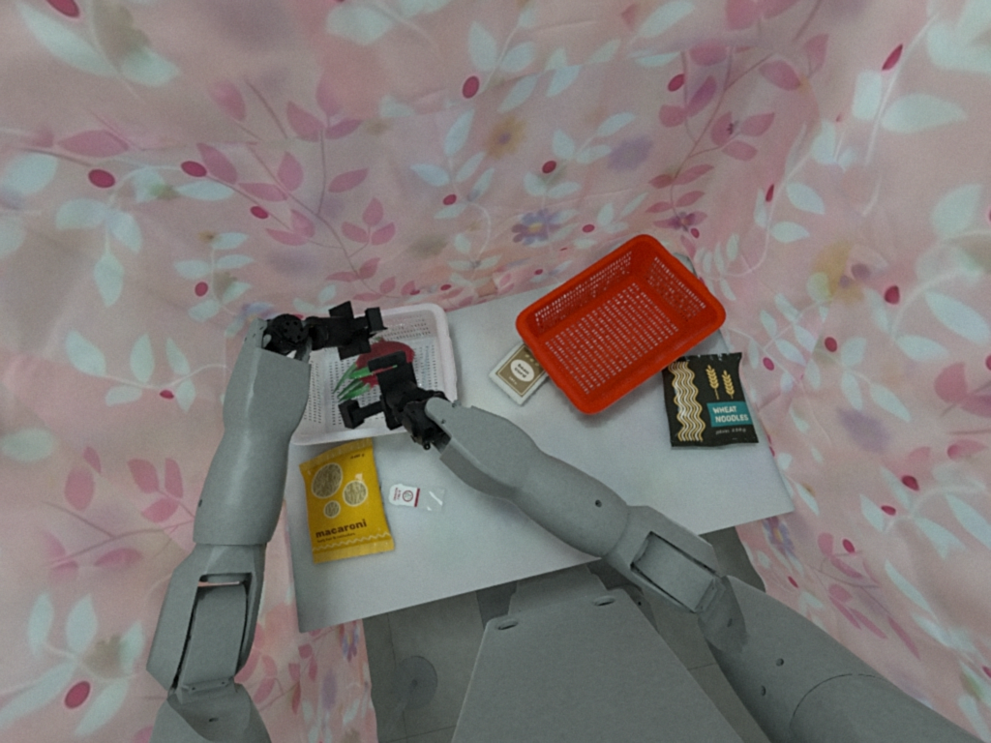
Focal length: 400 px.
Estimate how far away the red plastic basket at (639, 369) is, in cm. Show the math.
Physical span ≈ 36.8 cm
Opposite edges: (545, 372), (690, 270)
Span in the image = sqrt((690 - 545)^2 + (372 - 270)^2) = 177 px
Distance from the camera = focal length * physical span / span in the image = 400 * 36.8 / 177 = 83.2 cm
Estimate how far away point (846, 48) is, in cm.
44.6
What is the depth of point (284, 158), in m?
0.489
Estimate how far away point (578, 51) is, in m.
0.487
